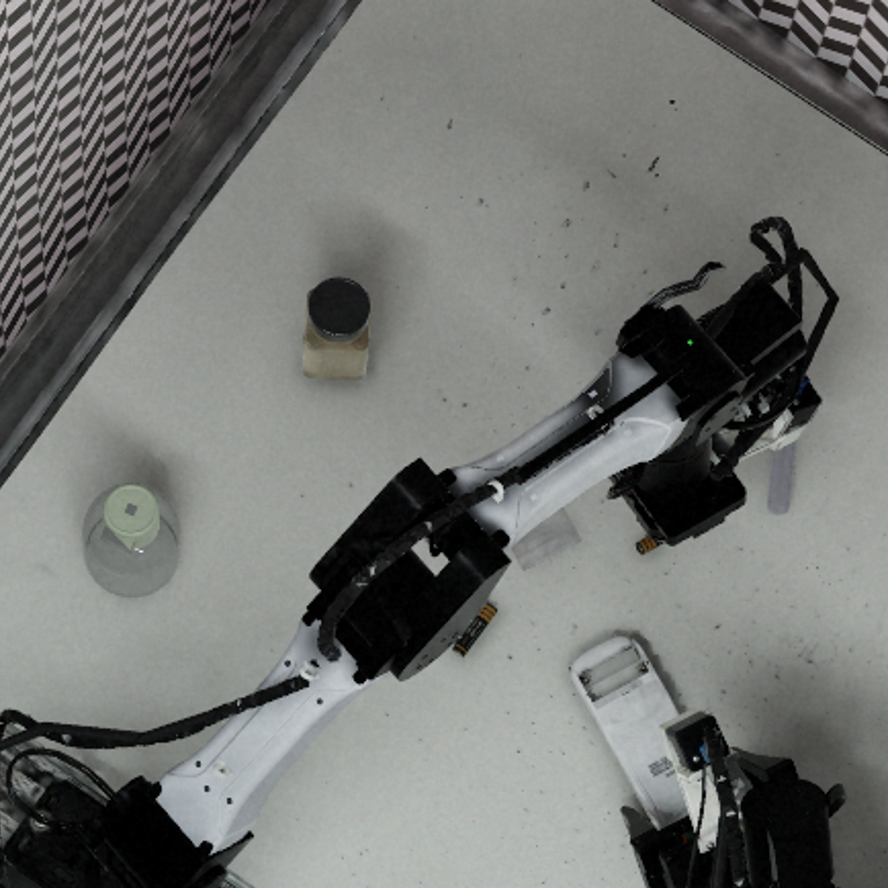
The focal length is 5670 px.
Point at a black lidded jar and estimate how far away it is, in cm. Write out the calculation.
Location: (348, 365)
Opposite edges: (302, 342), (368, 347)
Span in pixels = √((368 - 302)² + (347 - 342)²) = 66 px
Physical span ≈ 4.5 cm
Distance from the camera = focal length · physical span / span in pixels = 5670 · 4.5 / 66 = 386.6 cm
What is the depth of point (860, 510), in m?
3.964
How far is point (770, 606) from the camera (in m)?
3.945
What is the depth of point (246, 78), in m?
4.094
